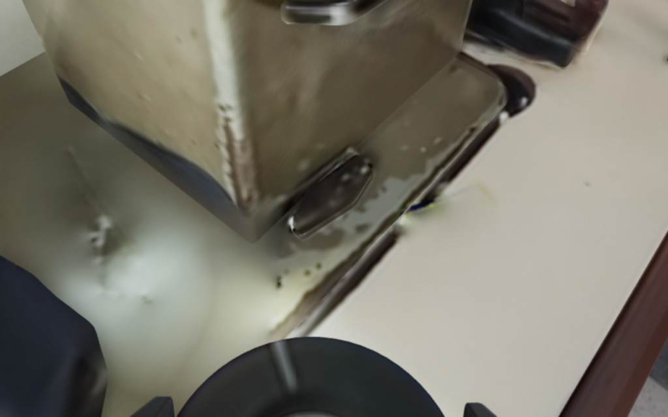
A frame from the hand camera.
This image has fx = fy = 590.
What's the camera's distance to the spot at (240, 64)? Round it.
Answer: 15 centimeters
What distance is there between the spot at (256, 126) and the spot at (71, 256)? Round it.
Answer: 9 centimeters
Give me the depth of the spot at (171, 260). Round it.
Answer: 21 centimeters
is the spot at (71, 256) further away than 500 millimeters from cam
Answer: Nope
